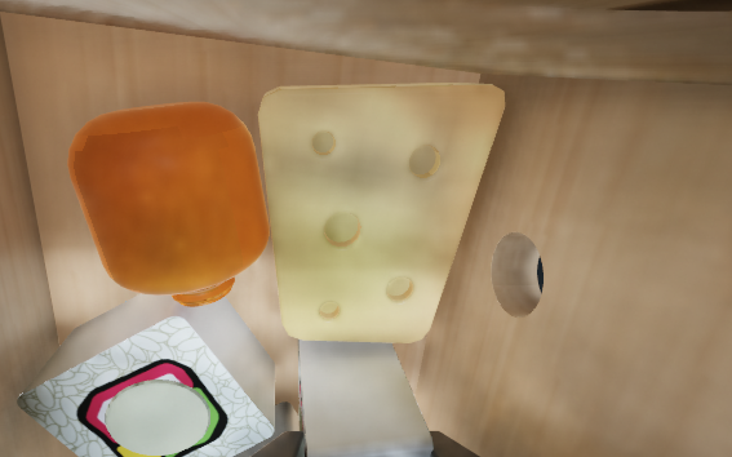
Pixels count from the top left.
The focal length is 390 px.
Question: How far into the scene is pixel x=356, y=203, counting from the camera?
Answer: 72 mm.

Question: Roughly how much farther back than pixel x=644, y=38 is the orange toy at x=186, y=213?
Answer: 38 mm.

Question: From the camera, how far is pixel x=409, y=123?
Answer: 69 mm.

